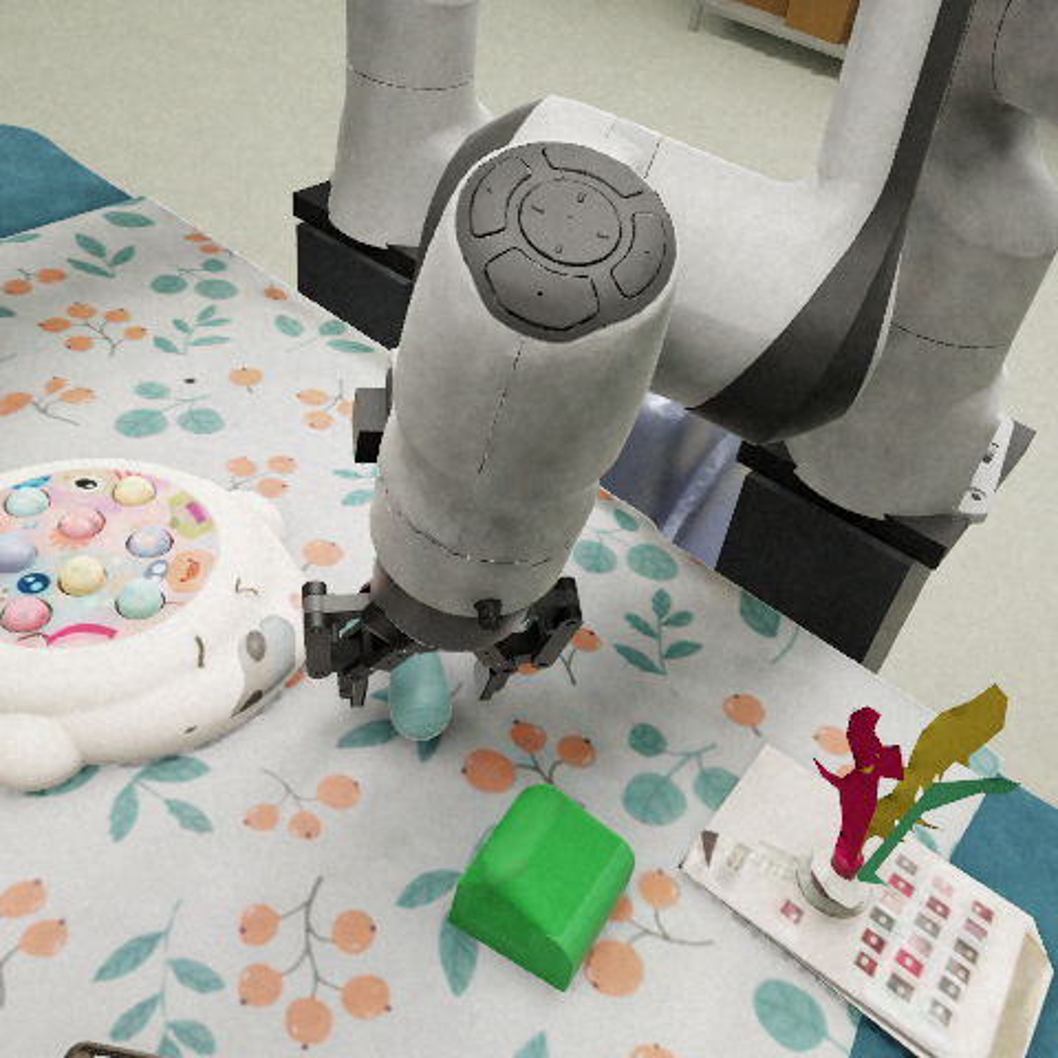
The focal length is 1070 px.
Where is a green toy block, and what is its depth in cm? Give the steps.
Location: (560, 862)
Endpoints: (500, 954), (588, 811)
Apparent size = sqrt((588 - 500)**2 + (954 - 811)**2) = 168 px
True size ~ 7.8 cm
Distance = focal length * true size / apparent size = 1070 * 7.8 / 168 = 49.7 cm
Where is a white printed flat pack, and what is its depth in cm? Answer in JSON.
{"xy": [909, 951], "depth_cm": 54.2}
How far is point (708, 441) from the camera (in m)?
0.970
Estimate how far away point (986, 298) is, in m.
0.678
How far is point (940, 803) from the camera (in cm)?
47.3
